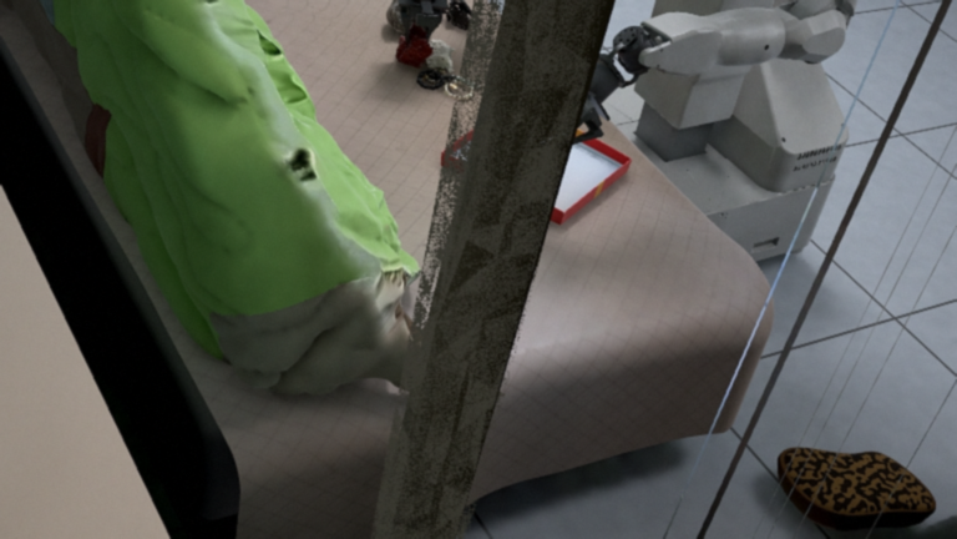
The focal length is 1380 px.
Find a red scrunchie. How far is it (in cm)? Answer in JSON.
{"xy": [413, 50], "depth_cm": 282.6}
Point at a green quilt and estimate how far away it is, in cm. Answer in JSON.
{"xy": [222, 95], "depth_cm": 187.2}
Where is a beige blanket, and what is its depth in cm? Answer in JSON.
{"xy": [360, 337], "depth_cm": 195.5}
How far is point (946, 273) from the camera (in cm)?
331.1
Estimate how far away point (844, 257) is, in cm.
328.9
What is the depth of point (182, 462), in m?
2.16
